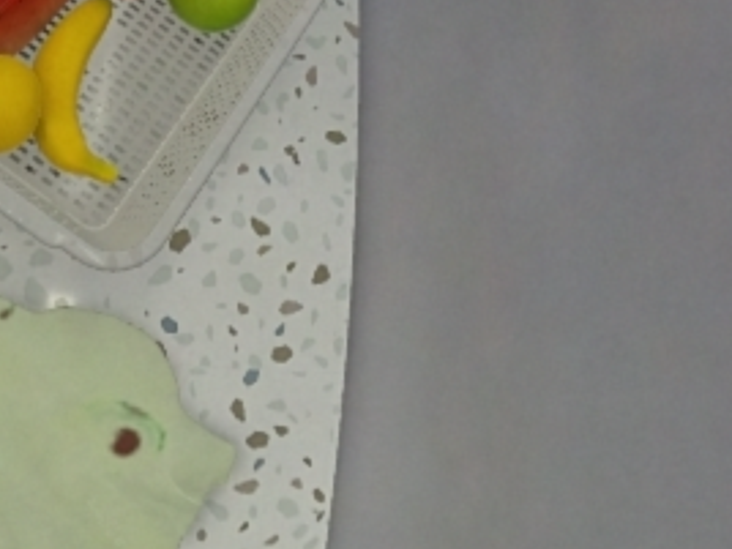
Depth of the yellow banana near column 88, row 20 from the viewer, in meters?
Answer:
~0.494 m
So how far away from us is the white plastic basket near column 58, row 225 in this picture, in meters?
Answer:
~0.413 m
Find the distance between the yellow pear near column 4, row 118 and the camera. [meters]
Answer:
~0.426 m
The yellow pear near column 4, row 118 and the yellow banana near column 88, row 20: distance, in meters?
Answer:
~0.122 m
